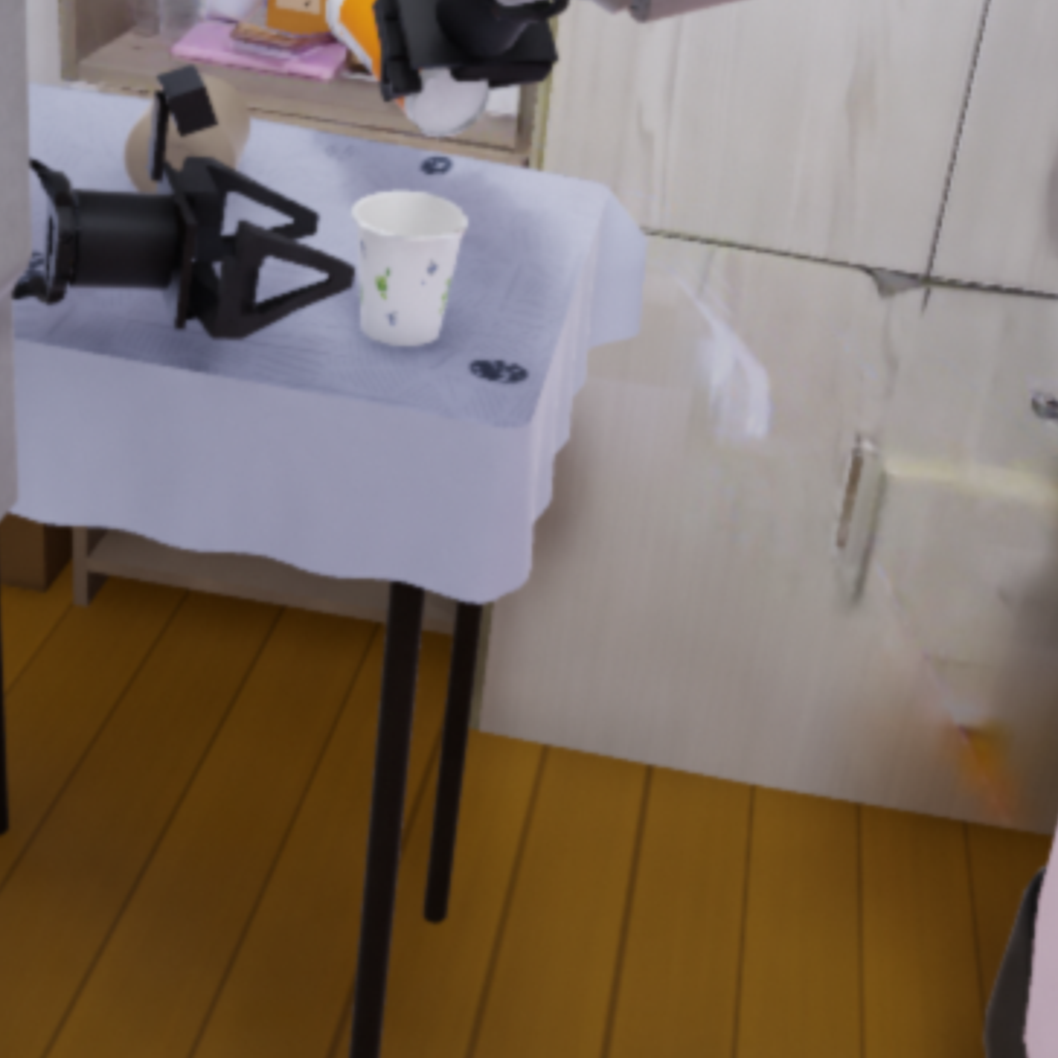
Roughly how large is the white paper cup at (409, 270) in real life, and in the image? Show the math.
Real span: about 10.1 cm
Opposite edges: (409, 192), (409, 345)
Span in the image = 345 - 192 = 153 px
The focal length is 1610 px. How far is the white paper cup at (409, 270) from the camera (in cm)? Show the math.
Distance from the camera = focal length * real span / span in the image = 1610 * 10.1 / 153 = 106.3 cm
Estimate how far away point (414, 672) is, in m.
1.084
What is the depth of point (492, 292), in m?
1.102
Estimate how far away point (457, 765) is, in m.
1.496
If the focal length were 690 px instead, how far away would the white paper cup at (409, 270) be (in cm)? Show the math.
Distance from the camera = focal length * real span / span in the image = 690 * 10.1 / 153 = 45.5 cm
